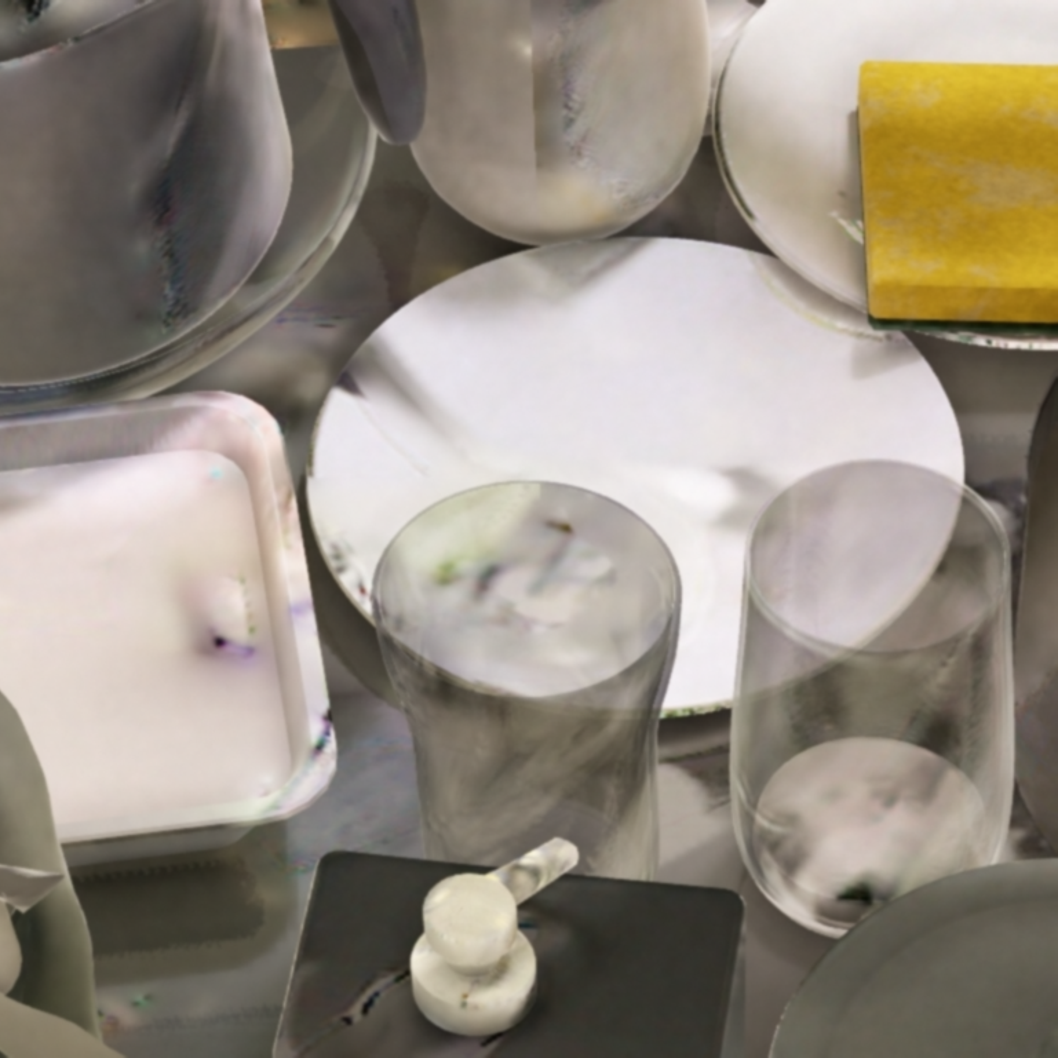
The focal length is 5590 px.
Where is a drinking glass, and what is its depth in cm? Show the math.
Position in the image: (830, 732)
Edges: (732, 698), (1013, 698)
Apparent span = 1013 - 732 = 281 px
Actual span ≈ 7.1 cm
Depth = focal length × actual span / apparent span = 5590 × 7.1 / 281 = 141.2 cm
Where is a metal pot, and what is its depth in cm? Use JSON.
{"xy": [46, 216], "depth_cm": 155.1}
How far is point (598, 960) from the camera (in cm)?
126.6
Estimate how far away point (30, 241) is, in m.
1.557
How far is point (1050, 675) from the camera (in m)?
1.700
